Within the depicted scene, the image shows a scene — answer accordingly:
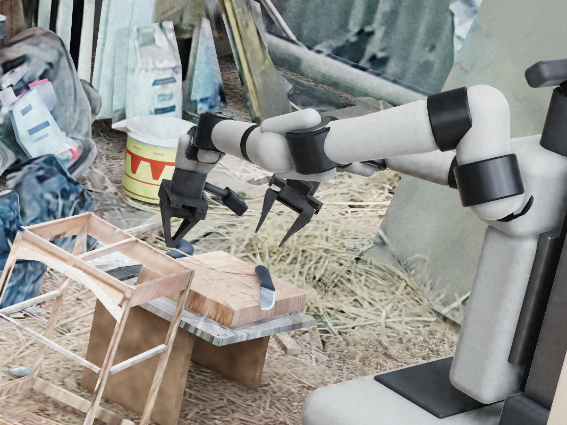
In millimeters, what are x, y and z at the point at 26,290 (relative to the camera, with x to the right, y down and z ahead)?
(-476, 145, 3896)

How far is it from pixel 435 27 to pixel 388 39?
0.15 meters

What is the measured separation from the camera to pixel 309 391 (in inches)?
150.25

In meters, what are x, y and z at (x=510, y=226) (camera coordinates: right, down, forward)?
(0.345, 0.021, 3.188)

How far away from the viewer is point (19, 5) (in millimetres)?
4782

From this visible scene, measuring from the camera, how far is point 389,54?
549.7cm

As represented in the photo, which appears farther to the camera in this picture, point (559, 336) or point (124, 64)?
point (124, 64)

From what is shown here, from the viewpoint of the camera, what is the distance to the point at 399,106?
3.16m

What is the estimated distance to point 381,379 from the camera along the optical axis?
3.42 m

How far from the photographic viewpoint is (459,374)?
3312 millimetres

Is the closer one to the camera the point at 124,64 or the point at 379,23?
the point at 124,64

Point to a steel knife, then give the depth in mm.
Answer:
[267, 289], 3656 mm

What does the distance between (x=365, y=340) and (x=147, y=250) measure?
0.78 meters

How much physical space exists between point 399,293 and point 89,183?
0.79 meters

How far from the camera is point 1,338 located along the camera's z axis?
12.353 ft

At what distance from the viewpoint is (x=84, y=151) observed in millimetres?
4464

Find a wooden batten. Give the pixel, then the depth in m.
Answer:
(288,343), 3.965 m

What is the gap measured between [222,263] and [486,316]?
656 millimetres
